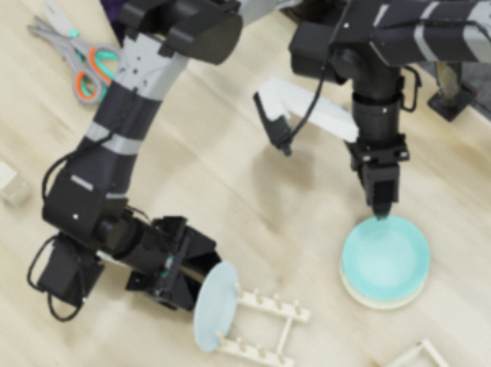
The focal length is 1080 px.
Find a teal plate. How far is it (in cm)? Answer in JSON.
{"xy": [393, 256], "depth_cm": 140.9}
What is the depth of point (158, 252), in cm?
130.3
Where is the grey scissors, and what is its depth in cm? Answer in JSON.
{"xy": [97, 78], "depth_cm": 152.5}
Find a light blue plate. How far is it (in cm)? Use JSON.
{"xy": [210, 317], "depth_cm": 134.3}
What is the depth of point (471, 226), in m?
1.429
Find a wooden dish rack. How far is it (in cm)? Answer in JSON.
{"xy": [252, 354], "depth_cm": 136.5}
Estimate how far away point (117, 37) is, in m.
1.534
